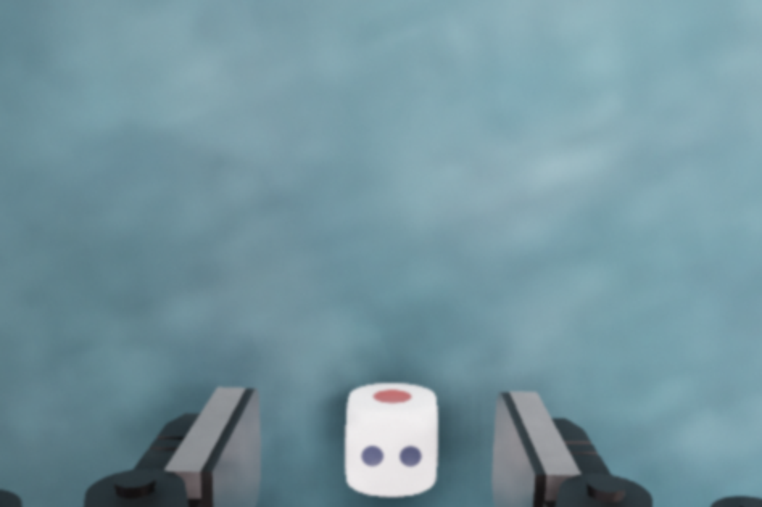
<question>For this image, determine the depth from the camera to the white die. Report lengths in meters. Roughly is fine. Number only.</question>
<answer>0.15</answer>
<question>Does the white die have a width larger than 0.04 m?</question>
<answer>nope</answer>
